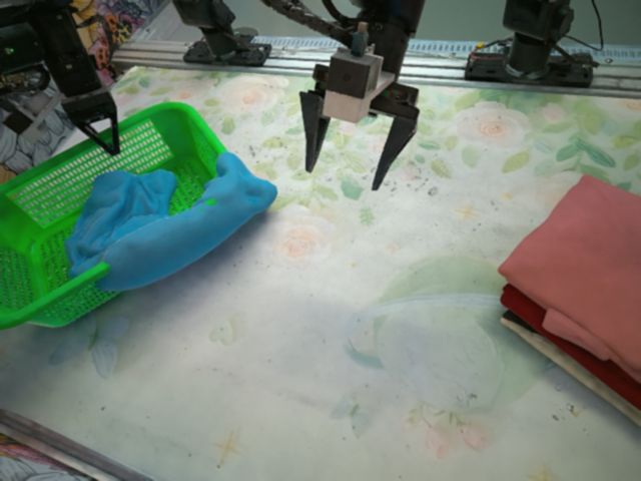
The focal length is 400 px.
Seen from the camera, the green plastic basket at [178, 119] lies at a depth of 65.8 cm.
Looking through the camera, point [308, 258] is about 56.4 cm away.
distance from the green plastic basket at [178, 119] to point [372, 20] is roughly 40.6 cm
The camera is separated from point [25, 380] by 53.4 cm.
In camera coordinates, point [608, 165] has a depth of 56.6 cm.
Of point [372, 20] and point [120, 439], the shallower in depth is point [372, 20].
